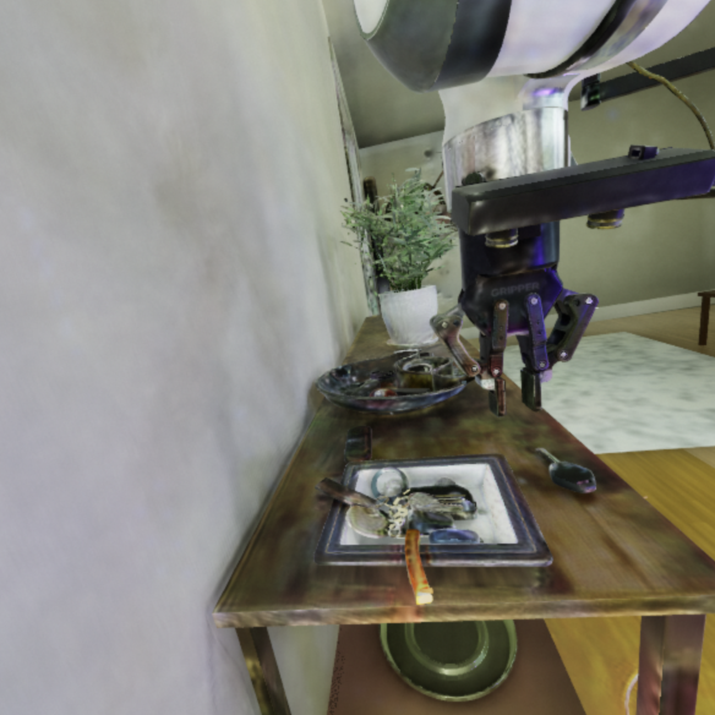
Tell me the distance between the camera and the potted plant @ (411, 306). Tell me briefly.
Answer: It's about 39.0in away.
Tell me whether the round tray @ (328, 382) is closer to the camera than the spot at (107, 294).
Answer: no
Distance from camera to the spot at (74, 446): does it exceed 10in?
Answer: no
